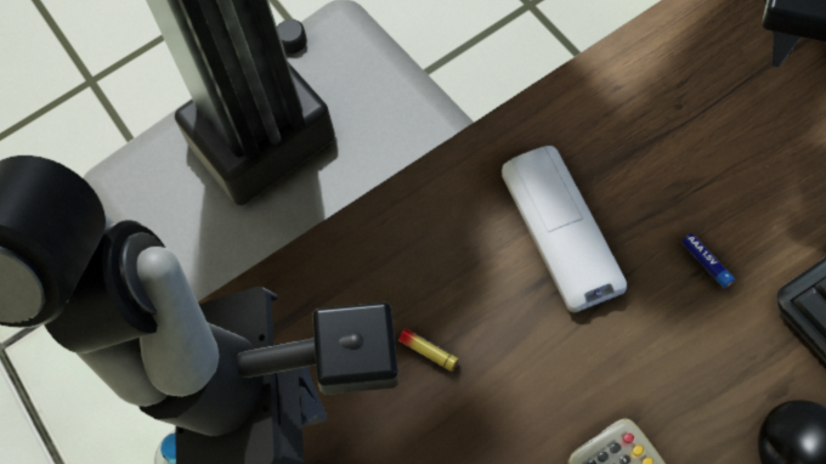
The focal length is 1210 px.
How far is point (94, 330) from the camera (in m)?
0.592
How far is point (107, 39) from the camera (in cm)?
193.0
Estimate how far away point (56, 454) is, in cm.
161.7
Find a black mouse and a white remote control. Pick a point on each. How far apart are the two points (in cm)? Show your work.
Black mouse: at (807, 462), depth ~ 75.3 cm
White remote control: at (573, 275), depth ~ 84.8 cm
Offset in the image plane ~ 16.4 cm
Depth offset = 84.8 - 75.3 = 9.5 cm
Straight-line distance = sqrt(offset in the image plane**2 + depth offset**2) = sqrt(16.4**2 + 9.5**2) = 19.0 cm
